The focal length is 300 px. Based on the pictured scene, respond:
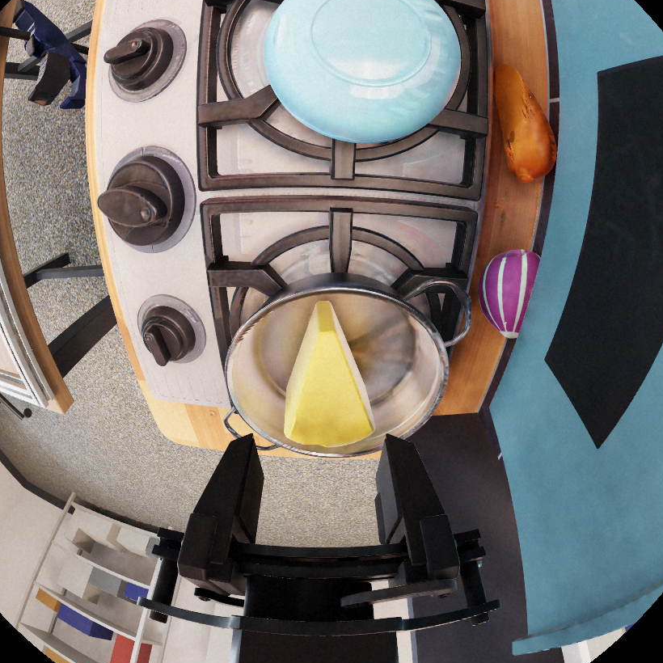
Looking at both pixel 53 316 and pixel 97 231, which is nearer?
pixel 97 231

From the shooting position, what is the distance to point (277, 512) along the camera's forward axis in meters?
1.376

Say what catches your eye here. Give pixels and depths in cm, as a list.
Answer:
- knob (165, 339): 15.6 cm
- cheese wedge (316, 382): 11.5 cm
- light blue dish (339, 60): 6.6 cm
- orange food (529, 149): 10.4 cm

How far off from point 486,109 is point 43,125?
109.9 centimetres

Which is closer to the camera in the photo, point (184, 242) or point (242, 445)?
point (242, 445)

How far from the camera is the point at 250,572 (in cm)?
6.4

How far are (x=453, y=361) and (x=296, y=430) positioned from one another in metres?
0.127

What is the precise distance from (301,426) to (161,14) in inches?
8.45

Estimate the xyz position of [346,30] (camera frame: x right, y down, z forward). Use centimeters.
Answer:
(0.6, -9.2, 6.0)

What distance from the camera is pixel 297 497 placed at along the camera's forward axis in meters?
1.278

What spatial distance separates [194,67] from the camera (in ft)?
0.310

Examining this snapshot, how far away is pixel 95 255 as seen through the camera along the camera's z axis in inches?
26.59

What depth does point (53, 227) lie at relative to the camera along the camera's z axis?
617mm

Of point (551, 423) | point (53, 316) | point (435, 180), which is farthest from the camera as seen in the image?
point (53, 316)

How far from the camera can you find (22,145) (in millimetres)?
457

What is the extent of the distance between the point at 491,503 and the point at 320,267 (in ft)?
0.580

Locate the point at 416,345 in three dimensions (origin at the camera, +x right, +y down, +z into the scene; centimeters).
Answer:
(4.3, 0.7, 15.0)

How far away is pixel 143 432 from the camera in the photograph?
1.067 meters
